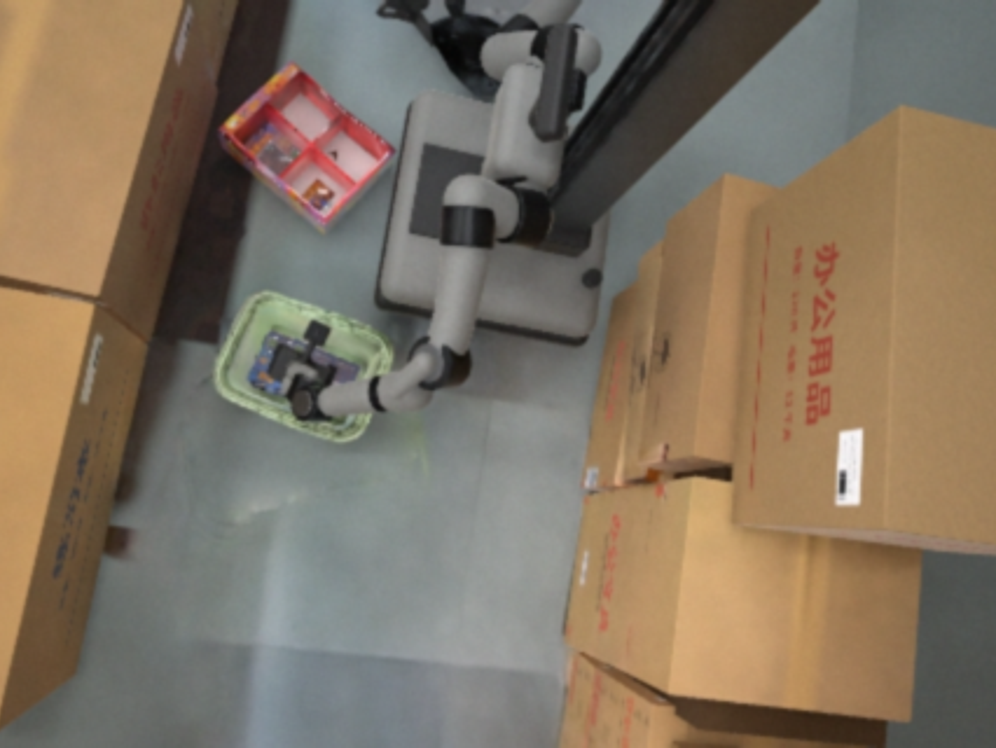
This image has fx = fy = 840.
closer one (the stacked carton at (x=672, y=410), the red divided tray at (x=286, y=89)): stacked carton
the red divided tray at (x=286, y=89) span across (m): 0.31
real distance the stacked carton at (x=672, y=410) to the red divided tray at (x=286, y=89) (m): 1.11
